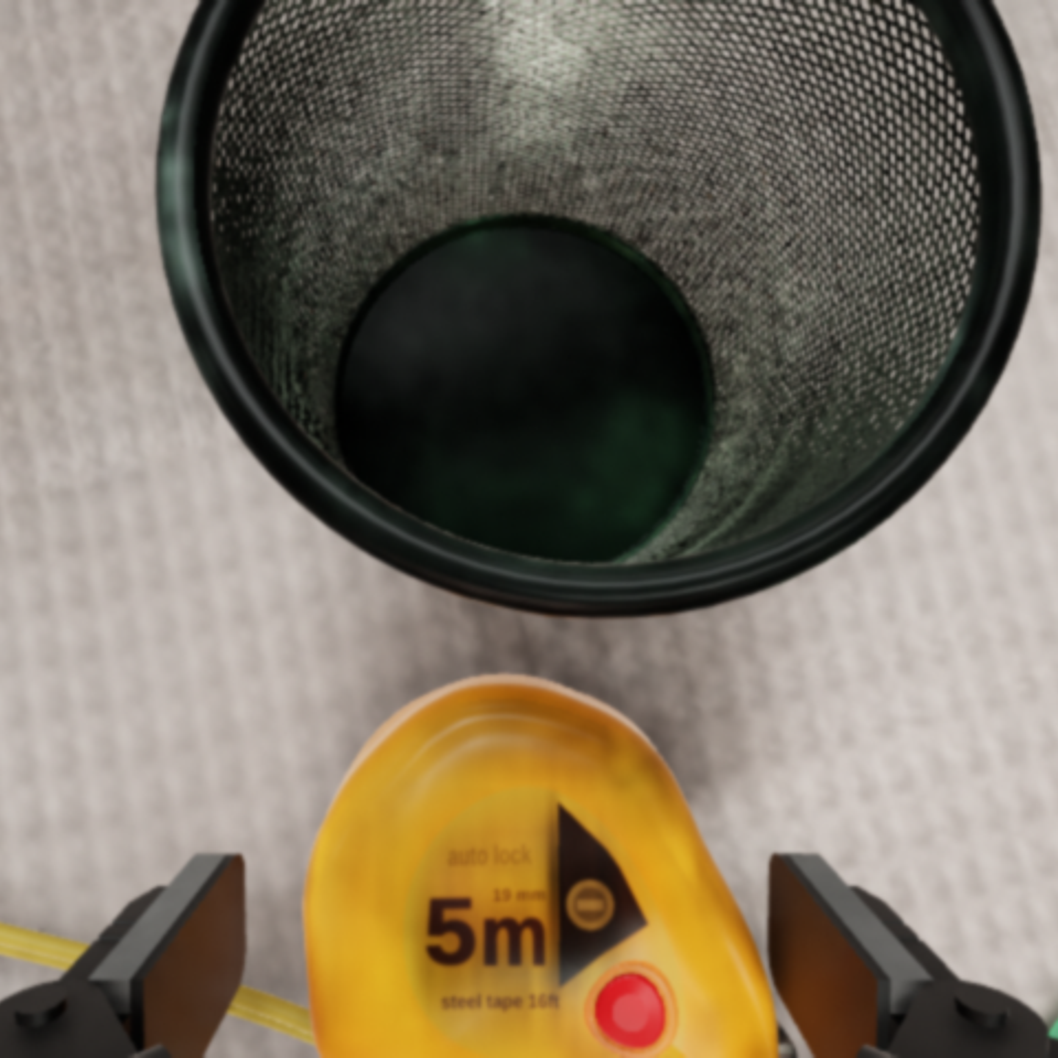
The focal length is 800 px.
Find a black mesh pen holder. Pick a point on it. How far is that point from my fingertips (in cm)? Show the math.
Where the fingertips would meet: at (506, 892), depth ≈ 13.7 cm
Black mesh pen holder: at (569, 373), depth ≈ 16.7 cm
Forward = object depth − fingertip depth = 16.7 − 13.7 = 3.0 cm
Right of the fingertips ≈ 1.4 cm
Down from the fingertips ≈ -9.4 cm
Total distance = √(forward² + right² + down²) = √(3.0² + 1.4² + (-9.4)²) = 10.0 cm
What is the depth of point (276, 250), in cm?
11.2
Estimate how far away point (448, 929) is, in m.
0.124
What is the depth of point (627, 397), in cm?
16.7
